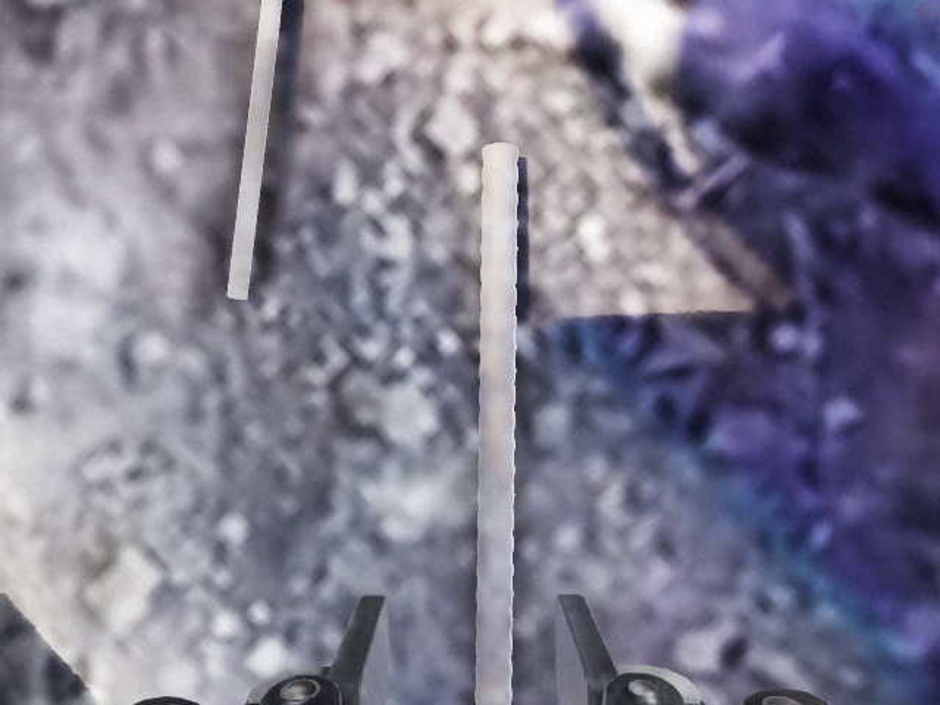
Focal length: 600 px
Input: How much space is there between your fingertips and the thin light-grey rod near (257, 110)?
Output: 133 mm.
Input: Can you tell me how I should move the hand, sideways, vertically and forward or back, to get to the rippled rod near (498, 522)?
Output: 6 mm right; 24 mm up; 6 mm forward.
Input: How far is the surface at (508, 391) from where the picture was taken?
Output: 143 mm.
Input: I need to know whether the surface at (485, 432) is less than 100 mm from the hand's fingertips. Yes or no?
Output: Yes.
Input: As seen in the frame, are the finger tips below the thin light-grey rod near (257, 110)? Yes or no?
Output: Yes.
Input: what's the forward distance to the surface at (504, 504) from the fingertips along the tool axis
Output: 6 mm.
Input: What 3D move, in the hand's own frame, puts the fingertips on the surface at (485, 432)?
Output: 3 mm right; 45 mm up; 8 mm forward.
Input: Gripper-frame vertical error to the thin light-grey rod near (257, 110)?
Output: 122 mm up.
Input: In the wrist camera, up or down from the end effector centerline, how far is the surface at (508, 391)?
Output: 54 mm up.
